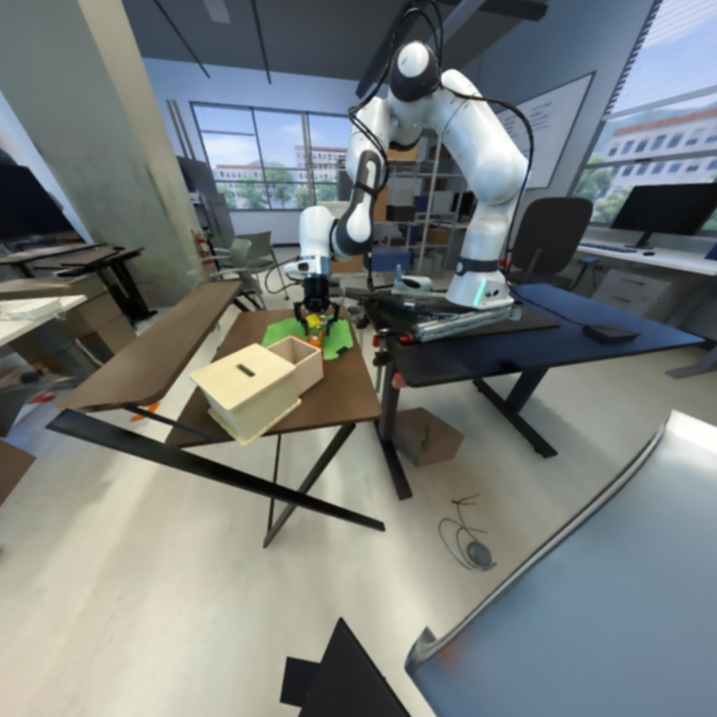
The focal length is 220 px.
How far do you reckon point (350,347) is from the wooden box at (249,396)?
A: 0.775 m
B: 0.380 m
Answer: B
I want to know how far the wooden box at (249,396) is from the camera.
A: 0.255 m
B: 0.169 m
C: 0.385 m
Answer: C
What's the z-distance of the white rounded capsule at (421,283) from the camera?
A: 2.179 m
B: 0.896 m
C: 0.574 m
D: 1.397 m
Answer: B
Give the 3D distance separating the white rounded capsule at (421,283) and point (487,111).
A: 1.969 m
B: 0.470 m
C: 0.962 m
Answer: B
